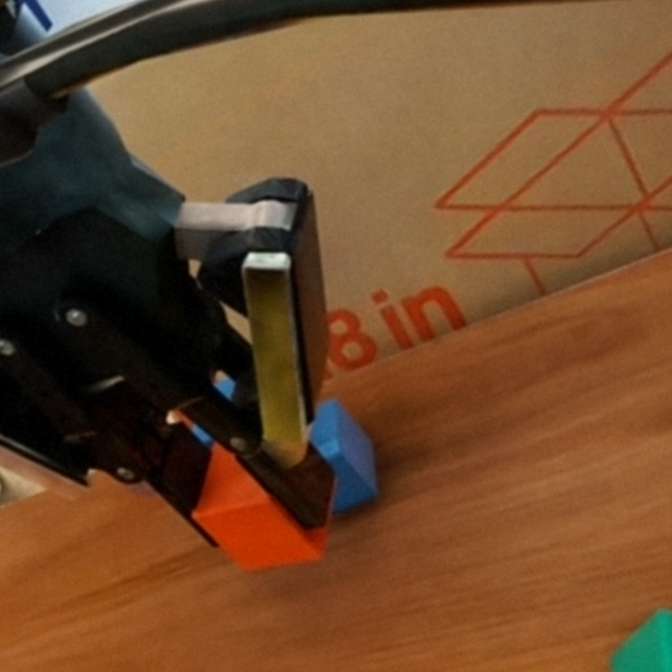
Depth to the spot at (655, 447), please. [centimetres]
30.5 centimeters

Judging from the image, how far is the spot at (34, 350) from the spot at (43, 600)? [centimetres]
23.4 centimeters

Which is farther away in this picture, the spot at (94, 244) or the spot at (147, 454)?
the spot at (147, 454)

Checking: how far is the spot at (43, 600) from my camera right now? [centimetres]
41.9 centimeters

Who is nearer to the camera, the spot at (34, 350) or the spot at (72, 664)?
the spot at (34, 350)

